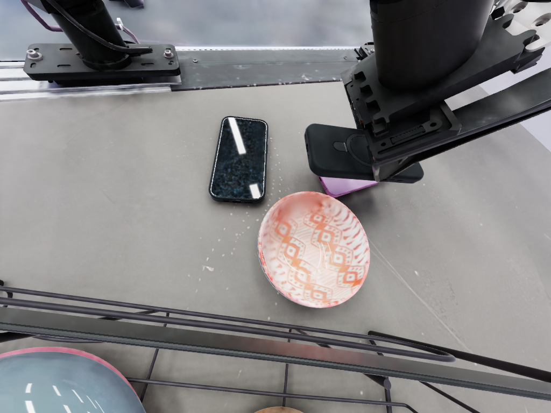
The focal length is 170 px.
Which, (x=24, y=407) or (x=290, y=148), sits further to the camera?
(x=290, y=148)

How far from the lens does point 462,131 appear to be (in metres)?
0.11

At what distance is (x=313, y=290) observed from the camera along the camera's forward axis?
0.611ft

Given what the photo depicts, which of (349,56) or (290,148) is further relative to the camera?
(349,56)

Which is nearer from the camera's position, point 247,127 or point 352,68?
point 352,68

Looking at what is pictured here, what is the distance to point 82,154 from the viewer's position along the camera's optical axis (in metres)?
0.23

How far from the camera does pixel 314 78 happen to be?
377mm

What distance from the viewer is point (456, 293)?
0.767ft

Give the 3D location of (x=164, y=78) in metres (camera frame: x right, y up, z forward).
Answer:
(-0.201, 0.232, 0.311)

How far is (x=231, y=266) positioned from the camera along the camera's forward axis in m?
0.21

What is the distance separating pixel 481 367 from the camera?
7.98 inches

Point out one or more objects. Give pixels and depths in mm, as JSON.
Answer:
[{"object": "black wire basket", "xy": [74, 332], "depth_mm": 48}, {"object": "black phone", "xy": [242, 177], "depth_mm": 242}, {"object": "plate", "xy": [46, 348], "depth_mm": 132}]

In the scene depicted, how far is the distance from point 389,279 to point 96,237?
1.189ft

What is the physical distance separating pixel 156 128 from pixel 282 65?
0.976 ft

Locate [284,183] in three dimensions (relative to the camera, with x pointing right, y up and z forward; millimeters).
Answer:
(14, 36, 263)

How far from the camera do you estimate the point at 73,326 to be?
51mm

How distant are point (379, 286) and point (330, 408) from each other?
0.445 feet

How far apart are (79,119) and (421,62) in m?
0.41
